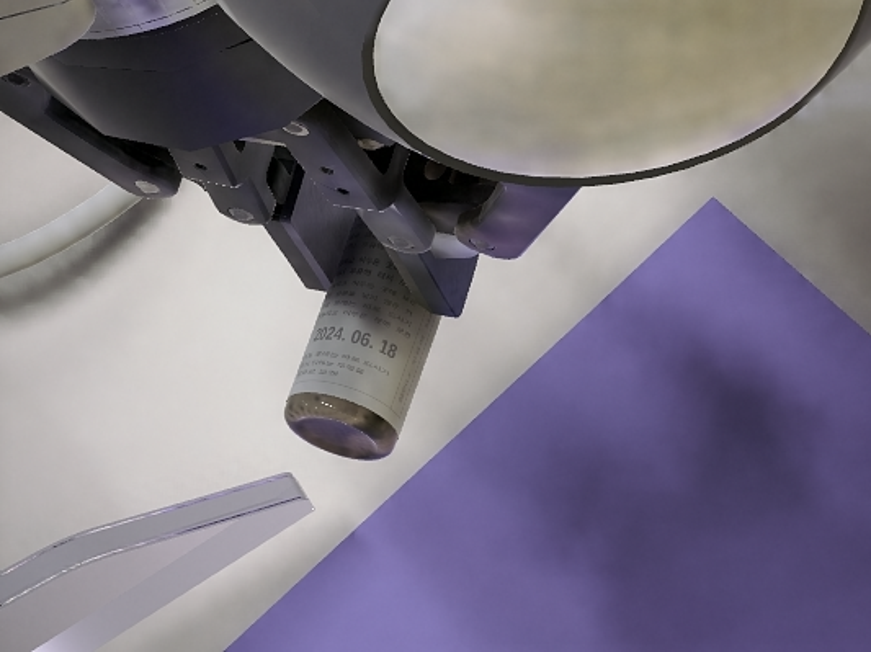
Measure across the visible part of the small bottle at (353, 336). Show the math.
Real size ≈ 2.4 cm
Edge pixels: (315, 322), (424, 362)
Apparent size = √((424 - 315)² + (362 - 322)²) = 116 px
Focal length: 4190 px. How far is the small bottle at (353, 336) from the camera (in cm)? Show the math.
Distance = focal length × real size / apparent size = 4190 × 2.4 / 116 = 86.7 cm
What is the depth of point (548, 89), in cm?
53.6
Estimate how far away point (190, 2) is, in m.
0.67
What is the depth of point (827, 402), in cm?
95.6
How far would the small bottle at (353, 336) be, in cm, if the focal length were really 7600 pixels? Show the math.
Distance = focal length × real size / apparent size = 7600 × 2.4 / 116 = 157.2 cm
